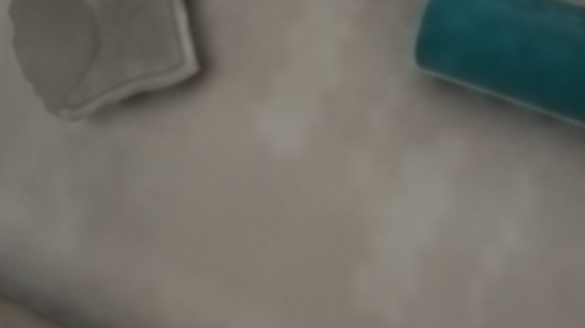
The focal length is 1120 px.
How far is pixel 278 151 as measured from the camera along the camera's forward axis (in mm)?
292

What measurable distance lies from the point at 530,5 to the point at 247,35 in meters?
0.078

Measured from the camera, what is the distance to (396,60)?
0.287 meters

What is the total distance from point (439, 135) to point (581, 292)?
5.1cm

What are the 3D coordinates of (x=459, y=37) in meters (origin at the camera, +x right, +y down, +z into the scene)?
(0.039, -0.029, 0.257)

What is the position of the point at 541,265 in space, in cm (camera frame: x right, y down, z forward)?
(6.1, 2.5, 27.6)

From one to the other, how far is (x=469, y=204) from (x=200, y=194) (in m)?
0.070

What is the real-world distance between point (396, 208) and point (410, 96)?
2.9cm

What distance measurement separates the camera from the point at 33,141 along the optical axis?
1.007 ft

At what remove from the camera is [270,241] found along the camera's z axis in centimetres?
29.1

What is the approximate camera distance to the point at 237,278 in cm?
29.2

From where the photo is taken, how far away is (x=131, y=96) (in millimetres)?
302

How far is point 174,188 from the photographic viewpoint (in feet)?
0.976

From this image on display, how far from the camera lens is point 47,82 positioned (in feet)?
1.005

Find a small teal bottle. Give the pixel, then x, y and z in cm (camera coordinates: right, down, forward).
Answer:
(514, 58), at (5.1, -2.4, 25.4)
